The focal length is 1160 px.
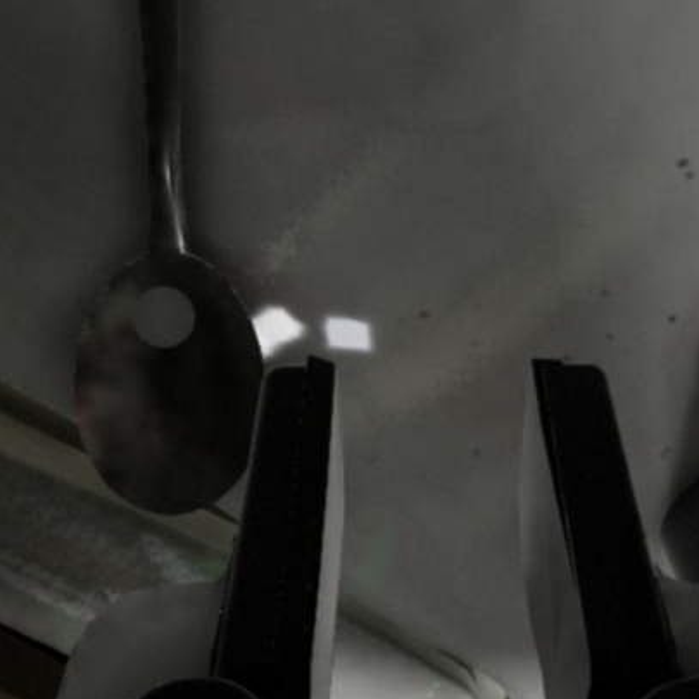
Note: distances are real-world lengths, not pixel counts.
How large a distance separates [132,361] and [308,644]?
6.30 inches

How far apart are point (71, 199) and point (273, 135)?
4.0 cm

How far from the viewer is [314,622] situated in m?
0.09

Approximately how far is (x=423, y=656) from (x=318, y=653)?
9.45 inches

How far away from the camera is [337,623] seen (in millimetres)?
308

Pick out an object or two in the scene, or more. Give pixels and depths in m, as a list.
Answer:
- metal spoon (138, 392): 0.240 m

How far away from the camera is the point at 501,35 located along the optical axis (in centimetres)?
21.2

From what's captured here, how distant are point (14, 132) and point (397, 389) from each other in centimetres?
9.5

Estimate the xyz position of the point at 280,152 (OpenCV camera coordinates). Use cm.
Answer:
(-1.3, -3.7, 22.0)

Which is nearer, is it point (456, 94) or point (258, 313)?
point (456, 94)

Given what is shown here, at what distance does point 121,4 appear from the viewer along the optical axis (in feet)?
0.66

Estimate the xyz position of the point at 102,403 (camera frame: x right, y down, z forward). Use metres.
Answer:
(-0.050, 0.011, 0.237)

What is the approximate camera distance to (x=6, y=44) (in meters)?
0.20

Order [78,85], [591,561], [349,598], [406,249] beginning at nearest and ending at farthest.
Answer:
1. [591,561]
2. [78,85]
3. [406,249]
4. [349,598]

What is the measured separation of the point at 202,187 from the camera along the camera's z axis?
0.727 ft

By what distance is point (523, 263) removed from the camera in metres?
0.24

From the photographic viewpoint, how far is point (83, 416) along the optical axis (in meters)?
0.23

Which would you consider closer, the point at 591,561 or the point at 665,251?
the point at 591,561
